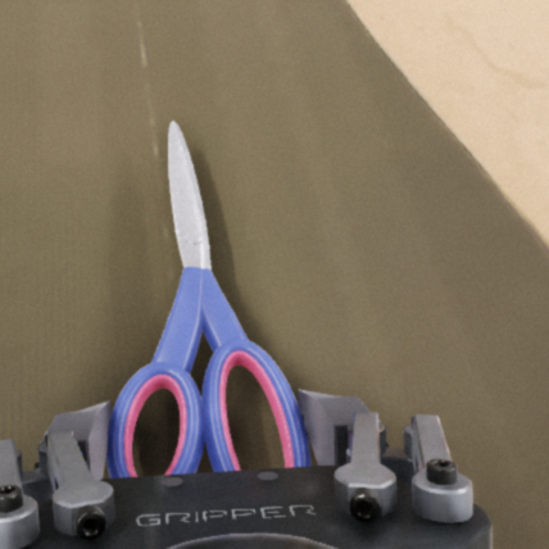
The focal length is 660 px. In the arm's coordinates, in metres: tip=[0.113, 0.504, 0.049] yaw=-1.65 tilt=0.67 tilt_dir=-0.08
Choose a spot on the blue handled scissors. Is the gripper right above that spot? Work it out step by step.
Blue handled scissors: at (199, 289)
Spot straight below the gripper: (202, 413)
Gap right in the picture ≈ 0.001 m
Gap up in the picture ≈ 0.038 m
Picture right, in the arm's axes = (cos(yaw), sin(yaw)) = (cos(-1.65), sin(-1.65)) = (-0.079, -0.997)
Picture up, in the arm's axes = (-sin(yaw), cos(yaw)) = (0.997, -0.079)
Move = gap right × picture right + gap up × picture up = 0.001 × (-0.079, -0.997) + 0.038 × (0.997, -0.079) = (0.038, -0.004) m
Target = tip + move = (0.113, 0.504) + (0.038, -0.004) = (0.151, 0.500) m
Length of the move = √(0.038² + (-0.004)²) = 0.038 m
Lined up (within 0.02 m)? 0.038 ≥ 0.02, so no
